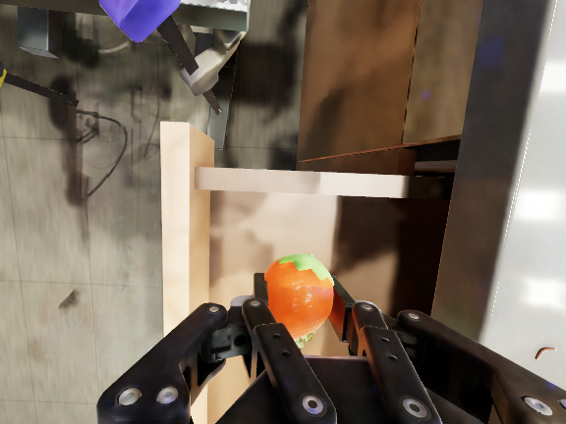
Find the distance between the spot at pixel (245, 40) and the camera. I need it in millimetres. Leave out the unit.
937
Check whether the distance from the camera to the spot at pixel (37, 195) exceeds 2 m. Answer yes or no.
No
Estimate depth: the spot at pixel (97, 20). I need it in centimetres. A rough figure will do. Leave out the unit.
86
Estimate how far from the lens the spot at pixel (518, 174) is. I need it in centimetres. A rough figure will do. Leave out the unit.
14
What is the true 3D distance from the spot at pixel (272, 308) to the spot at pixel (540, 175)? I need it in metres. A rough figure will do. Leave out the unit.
0.15
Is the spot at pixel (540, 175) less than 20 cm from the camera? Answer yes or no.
Yes
